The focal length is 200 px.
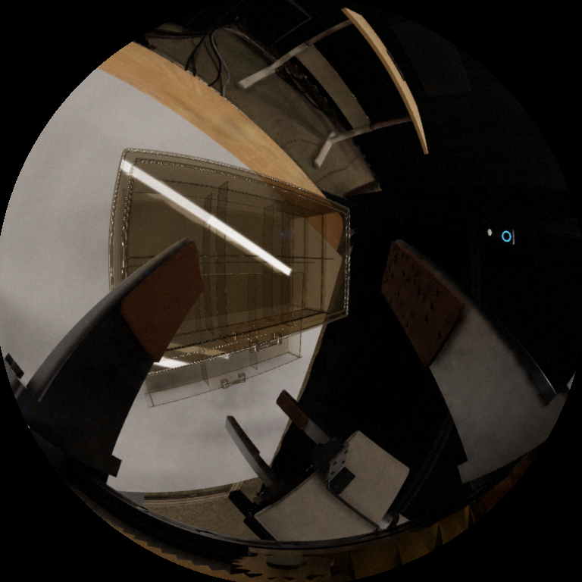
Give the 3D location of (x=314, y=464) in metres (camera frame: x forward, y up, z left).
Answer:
(0.126, -0.144, -0.020)

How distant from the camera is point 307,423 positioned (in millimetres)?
196

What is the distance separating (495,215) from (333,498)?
1.258m

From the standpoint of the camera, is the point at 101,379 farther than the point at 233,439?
No

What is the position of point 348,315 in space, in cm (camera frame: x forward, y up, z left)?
(136.3, -17.0, -40.0)

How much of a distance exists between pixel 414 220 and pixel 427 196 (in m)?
0.282

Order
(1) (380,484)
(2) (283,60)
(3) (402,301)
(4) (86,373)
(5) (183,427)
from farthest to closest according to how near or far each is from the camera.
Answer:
1. (2) (283,60)
2. (5) (183,427)
3. (1) (380,484)
4. (3) (402,301)
5. (4) (86,373)

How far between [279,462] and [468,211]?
2.019 m

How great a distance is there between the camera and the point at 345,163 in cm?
146.2

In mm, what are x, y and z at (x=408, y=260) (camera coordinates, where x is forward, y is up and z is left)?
(66, 11, -43)

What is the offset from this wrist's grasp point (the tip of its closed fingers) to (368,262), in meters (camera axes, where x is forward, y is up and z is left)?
(1.352, 0.201, -0.579)

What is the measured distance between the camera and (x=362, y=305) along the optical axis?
51.76 inches

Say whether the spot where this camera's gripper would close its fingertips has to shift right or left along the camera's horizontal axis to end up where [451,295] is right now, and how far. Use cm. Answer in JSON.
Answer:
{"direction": "right", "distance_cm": 4.2}

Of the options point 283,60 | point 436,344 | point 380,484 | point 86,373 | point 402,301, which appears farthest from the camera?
point 283,60

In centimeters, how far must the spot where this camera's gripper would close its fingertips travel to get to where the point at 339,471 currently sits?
18.4

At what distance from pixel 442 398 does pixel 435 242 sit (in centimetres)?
101.2

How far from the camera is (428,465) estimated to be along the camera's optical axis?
1.479ft

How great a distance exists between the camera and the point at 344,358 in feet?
4.074

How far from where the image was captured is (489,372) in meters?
0.028

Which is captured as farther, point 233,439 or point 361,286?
point 361,286

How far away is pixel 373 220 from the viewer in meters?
1.137

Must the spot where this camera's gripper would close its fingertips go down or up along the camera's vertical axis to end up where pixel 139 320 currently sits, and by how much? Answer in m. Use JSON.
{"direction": "down", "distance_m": 0.020}

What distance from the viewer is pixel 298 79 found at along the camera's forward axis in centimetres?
97.6

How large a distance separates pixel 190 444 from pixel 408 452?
1.127 metres

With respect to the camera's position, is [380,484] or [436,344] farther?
[380,484]

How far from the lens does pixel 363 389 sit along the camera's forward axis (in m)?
1.063

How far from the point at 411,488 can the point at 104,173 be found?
1.156 meters
